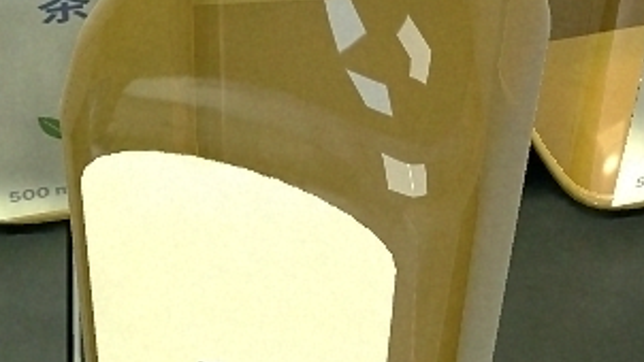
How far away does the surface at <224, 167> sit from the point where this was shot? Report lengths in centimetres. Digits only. 17.0
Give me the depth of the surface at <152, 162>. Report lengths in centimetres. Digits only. 17.4
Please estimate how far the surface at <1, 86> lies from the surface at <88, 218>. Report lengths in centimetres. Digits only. 11.6
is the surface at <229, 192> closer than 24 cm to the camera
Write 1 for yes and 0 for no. 1
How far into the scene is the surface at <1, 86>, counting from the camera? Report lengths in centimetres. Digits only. 29.3
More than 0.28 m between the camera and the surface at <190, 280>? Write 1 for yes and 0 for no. 0
